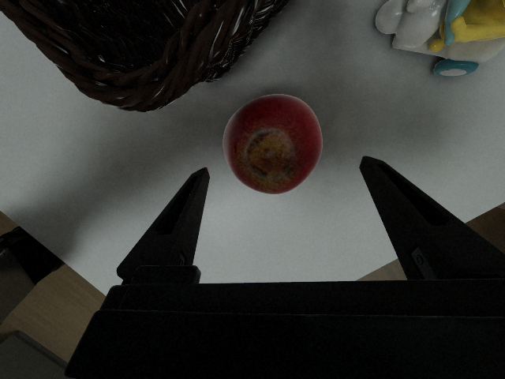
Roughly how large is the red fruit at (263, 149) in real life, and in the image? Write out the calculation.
Real span ≈ 6.9 cm
Edge pixels: (232, 171), (315, 115)
Span in pixels = √((315 - 232)² + (171 - 115)²) = 100 px
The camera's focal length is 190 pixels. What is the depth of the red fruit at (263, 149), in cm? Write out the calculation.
Distance from the camera = focal length · real span / span in pixels = 190 · 6.9 / 100 = 13.1 cm
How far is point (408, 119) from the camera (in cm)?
17.8
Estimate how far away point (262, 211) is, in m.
0.21
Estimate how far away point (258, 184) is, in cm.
13.8
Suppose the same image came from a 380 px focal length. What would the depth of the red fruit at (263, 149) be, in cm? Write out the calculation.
Distance from the camera = focal length · real span / span in pixels = 380 · 6.9 / 100 = 26.2 cm
